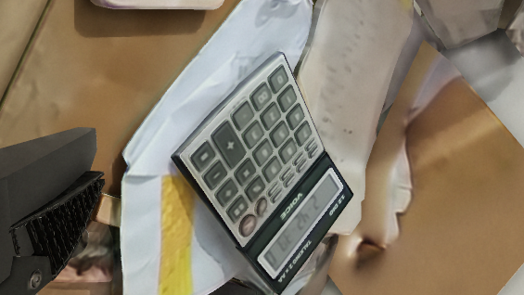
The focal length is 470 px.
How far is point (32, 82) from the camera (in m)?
0.247
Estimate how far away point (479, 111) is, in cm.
53.7
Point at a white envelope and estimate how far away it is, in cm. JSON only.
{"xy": [190, 263], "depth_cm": 38.1}
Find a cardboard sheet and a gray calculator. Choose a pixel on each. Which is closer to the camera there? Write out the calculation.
Cardboard sheet: pixel (446, 218), depth ≈ 50.1 cm
Gray calculator: pixel (262, 157), depth ≈ 38.6 cm
Comparison: 38.6 < 50.1
Closer to the camera: gray calculator
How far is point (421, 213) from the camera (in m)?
0.514
